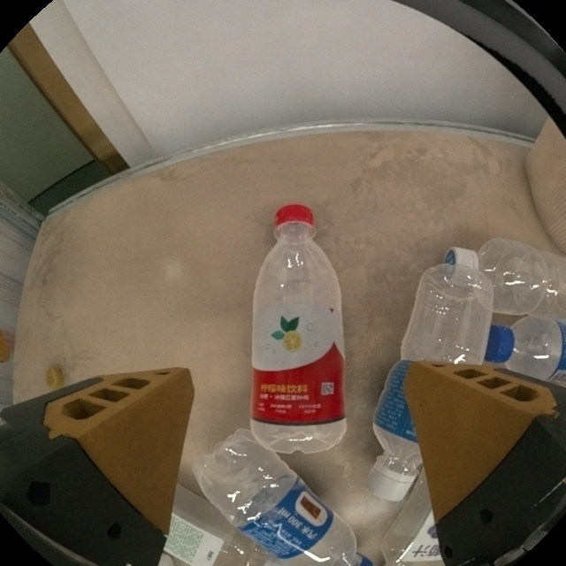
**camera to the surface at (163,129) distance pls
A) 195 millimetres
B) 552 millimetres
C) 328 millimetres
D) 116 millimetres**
C

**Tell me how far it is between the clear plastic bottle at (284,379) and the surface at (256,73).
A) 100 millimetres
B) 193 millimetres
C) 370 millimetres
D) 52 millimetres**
C

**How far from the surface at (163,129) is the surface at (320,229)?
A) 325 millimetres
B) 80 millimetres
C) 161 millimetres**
A

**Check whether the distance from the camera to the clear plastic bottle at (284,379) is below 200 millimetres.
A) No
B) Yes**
B

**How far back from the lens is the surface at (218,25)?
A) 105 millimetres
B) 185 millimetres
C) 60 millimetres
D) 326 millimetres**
B

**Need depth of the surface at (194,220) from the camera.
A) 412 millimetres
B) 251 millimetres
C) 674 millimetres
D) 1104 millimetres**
B

